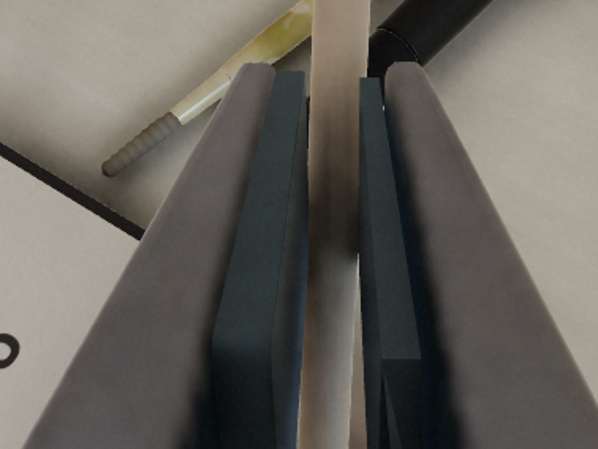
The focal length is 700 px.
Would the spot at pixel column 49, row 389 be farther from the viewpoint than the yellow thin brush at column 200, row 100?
no
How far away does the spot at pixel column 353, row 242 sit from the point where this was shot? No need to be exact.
It's roughly 0.08 m from the lens.
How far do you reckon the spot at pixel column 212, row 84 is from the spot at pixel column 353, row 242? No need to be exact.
That's roughly 0.08 m.
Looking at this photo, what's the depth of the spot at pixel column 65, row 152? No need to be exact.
About 0.15 m.
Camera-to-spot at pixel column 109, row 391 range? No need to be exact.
Somewhere near 0.03 m.
